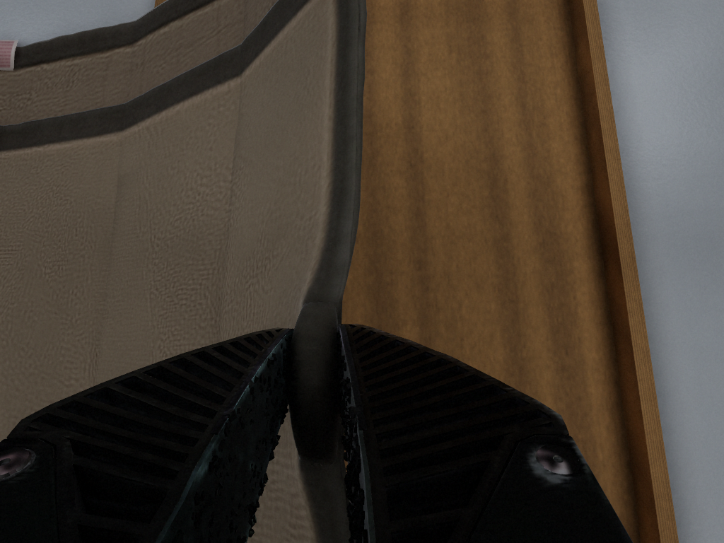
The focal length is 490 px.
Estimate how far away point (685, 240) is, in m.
0.277
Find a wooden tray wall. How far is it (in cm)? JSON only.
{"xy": [641, 384], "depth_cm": 23.3}
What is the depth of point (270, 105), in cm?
19.3
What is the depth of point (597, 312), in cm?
25.9
